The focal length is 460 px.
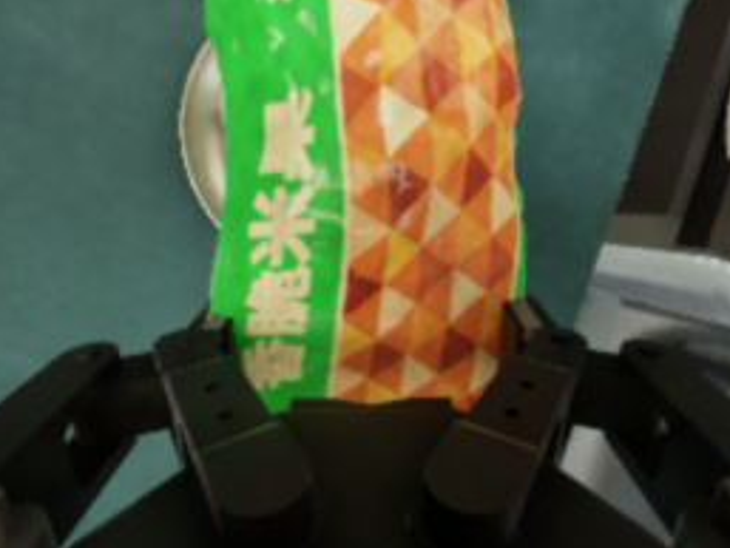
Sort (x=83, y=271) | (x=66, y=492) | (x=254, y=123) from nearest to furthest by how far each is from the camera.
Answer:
(x=66, y=492)
(x=254, y=123)
(x=83, y=271)

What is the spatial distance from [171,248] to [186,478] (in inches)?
7.08

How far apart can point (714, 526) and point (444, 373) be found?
0.071 metres

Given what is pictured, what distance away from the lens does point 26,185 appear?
0.740ft

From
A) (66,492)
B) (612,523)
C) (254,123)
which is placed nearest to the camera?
(612,523)

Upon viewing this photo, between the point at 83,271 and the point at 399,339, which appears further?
the point at 83,271

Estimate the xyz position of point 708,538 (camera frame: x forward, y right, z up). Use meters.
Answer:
(0.065, 0.051, -0.039)

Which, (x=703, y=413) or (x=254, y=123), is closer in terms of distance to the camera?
(x=703, y=413)

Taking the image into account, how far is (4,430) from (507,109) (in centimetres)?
12.5

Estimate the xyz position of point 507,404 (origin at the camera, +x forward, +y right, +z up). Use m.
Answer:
(0.076, 0.024, -0.022)

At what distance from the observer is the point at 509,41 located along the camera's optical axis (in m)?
0.120

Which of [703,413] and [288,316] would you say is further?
[288,316]

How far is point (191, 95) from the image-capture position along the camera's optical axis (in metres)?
0.209

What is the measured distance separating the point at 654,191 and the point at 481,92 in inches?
8.07

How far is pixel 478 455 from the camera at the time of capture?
0.062 m

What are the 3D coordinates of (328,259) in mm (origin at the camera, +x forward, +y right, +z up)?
(110, -8, 3)

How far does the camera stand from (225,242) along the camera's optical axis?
0.389 feet

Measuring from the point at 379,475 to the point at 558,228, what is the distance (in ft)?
0.678

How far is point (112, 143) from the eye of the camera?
22.5cm

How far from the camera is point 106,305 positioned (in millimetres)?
235

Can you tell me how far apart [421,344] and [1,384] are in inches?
8.89

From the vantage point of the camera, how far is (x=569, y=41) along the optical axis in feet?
0.747

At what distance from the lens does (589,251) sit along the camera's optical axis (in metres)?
0.244
